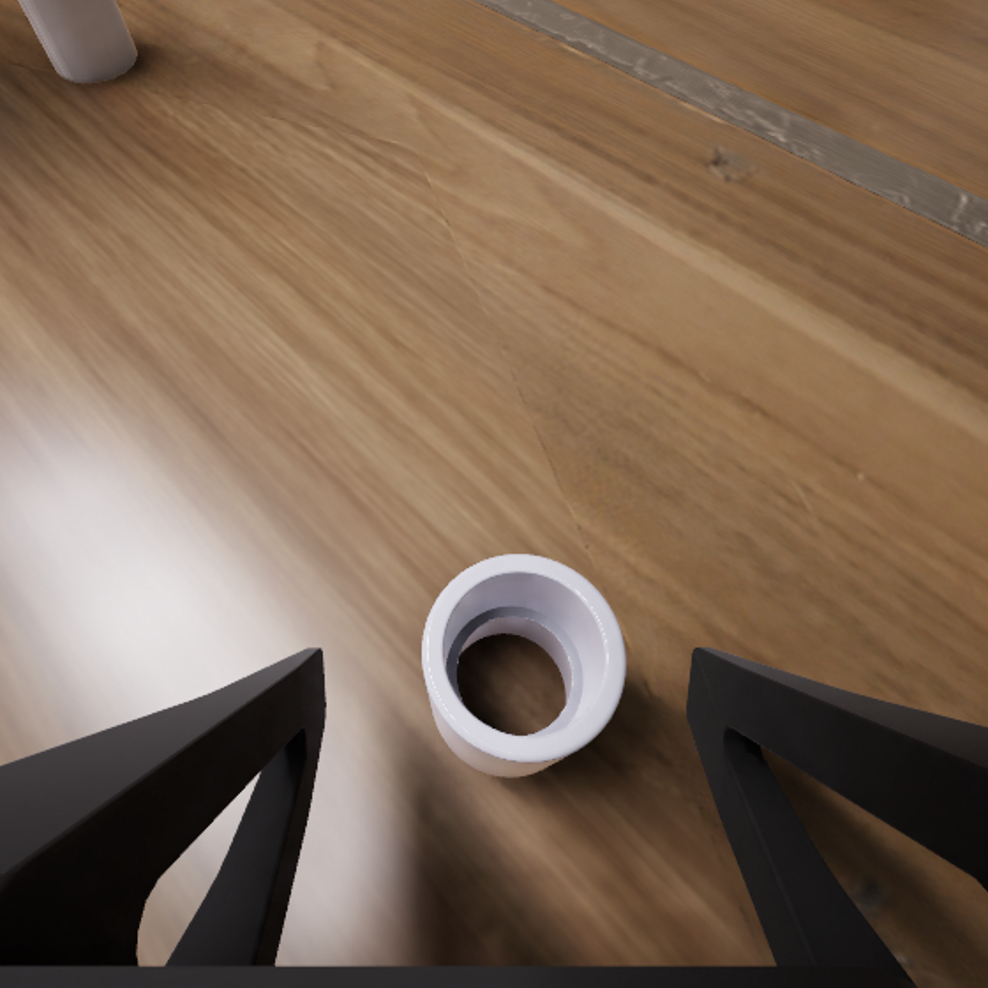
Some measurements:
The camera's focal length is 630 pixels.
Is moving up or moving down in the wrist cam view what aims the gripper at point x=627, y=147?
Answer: Up.
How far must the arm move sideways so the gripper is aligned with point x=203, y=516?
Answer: 0.073 meters left.
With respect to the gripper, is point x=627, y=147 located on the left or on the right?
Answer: Right.
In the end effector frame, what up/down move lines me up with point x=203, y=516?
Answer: 0.012 meters up.
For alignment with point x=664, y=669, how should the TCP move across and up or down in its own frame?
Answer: 0.038 meters right; 0.015 meters down.
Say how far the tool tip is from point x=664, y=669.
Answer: 0.048 meters.
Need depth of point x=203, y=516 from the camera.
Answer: 0.160 meters.
